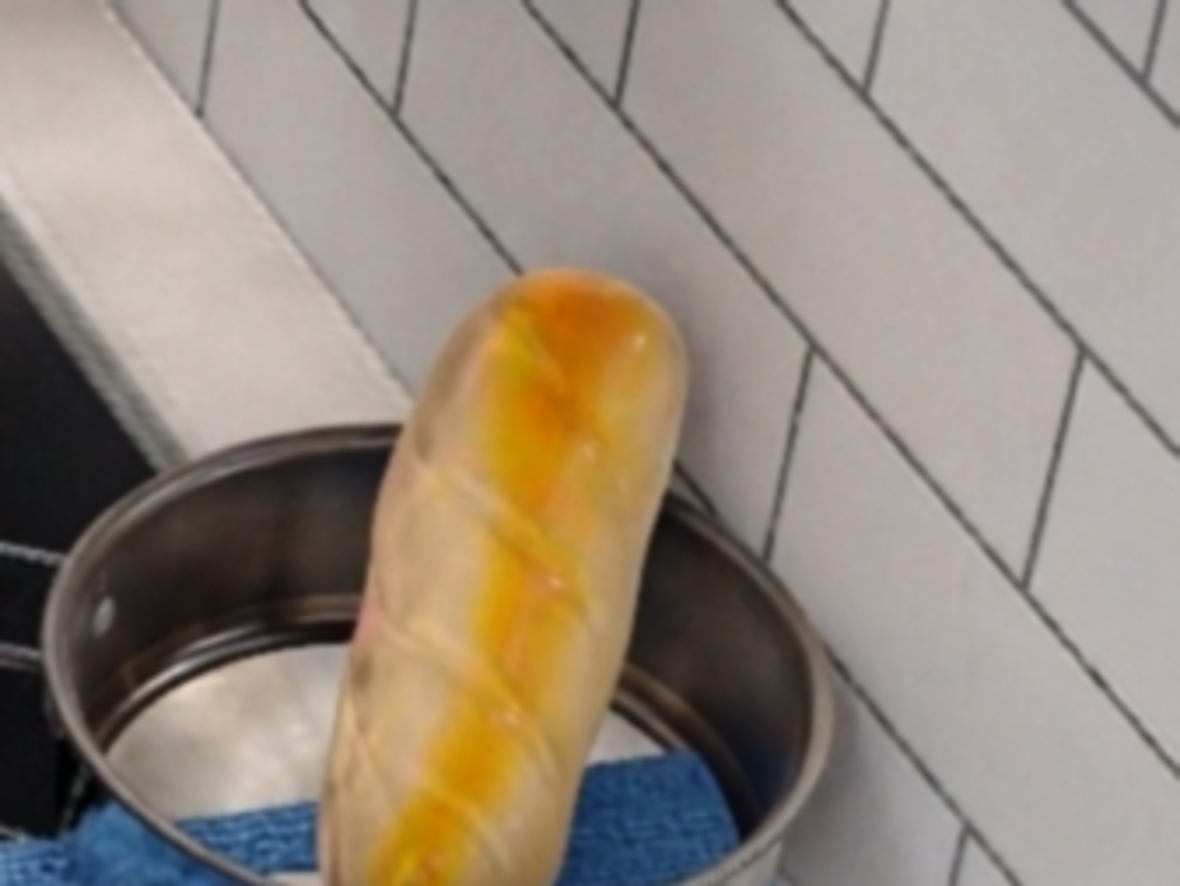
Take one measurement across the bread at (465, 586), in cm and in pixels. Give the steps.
Physical span ≈ 3.3 cm
Edges: (370, 563), (630, 626)
Apparent span = √((630 − 370)² + (626 − 563)²) = 268 px
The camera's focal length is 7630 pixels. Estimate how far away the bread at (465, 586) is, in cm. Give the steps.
Depth = focal length × physical span / apparent span = 7630 × 3.3 / 268 = 94.0 cm
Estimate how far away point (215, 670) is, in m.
0.978
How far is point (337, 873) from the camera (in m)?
0.925
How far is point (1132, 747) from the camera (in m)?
0.886
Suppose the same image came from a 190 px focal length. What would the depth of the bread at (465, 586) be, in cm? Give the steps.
Depth = focal length × physical span / apparent span = 190 × 3.3 / 268 = 2.3 cm
